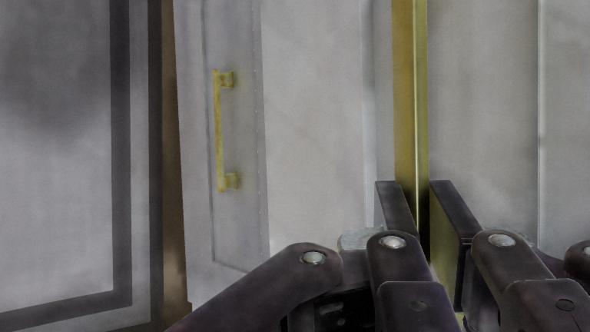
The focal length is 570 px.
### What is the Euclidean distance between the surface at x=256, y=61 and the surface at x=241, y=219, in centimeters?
Around 20.3 centimeters, point to point.

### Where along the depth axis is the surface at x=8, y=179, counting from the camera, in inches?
31.6 inches from the camera.

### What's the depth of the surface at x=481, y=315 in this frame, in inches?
It's 5.0 inches away.

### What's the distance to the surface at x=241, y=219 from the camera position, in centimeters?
I'd estimate 73.4 centimeters.

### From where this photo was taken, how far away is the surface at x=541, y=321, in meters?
Close to 0.091 meters.

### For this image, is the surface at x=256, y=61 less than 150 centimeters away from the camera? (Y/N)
Y

